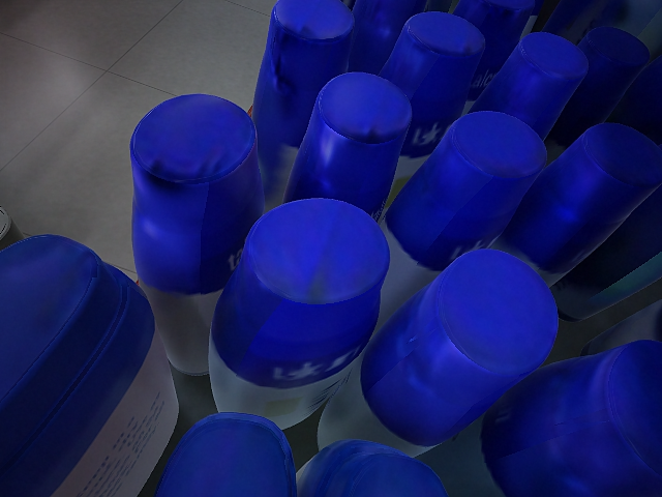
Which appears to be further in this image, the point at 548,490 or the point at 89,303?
the point at 548,490

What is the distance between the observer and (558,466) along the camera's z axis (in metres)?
0.088

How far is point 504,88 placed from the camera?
0.153 m

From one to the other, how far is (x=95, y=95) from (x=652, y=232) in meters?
1.444

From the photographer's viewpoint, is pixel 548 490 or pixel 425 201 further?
pixel 425 201

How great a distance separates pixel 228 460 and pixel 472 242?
0.308ft

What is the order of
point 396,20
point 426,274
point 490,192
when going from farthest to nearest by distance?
point 396,20
point 426,274
point 490,192

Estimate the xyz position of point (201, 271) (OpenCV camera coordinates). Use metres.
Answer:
(-0.032, 0.006, 0.107)

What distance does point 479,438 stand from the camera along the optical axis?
0.111 meters

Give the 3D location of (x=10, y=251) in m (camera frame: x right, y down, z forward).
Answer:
(-0.053, 0.000, 0.070)

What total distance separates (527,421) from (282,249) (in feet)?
0.223

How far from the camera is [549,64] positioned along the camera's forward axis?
14.4cm

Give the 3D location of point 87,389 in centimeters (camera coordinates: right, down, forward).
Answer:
(-4.3, 2.5, 7.5)

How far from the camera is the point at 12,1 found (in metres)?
1.424

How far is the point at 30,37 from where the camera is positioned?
134.7 centimetres

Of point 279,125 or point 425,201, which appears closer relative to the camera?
point 425,201

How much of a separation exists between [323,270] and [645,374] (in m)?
0.066

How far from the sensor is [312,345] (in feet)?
0.301

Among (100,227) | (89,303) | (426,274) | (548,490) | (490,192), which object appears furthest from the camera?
(100,227)

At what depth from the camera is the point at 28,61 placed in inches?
50.76

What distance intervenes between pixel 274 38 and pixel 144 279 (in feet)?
0.261

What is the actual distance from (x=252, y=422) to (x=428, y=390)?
0.041m

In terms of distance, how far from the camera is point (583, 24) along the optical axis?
0.238 meters
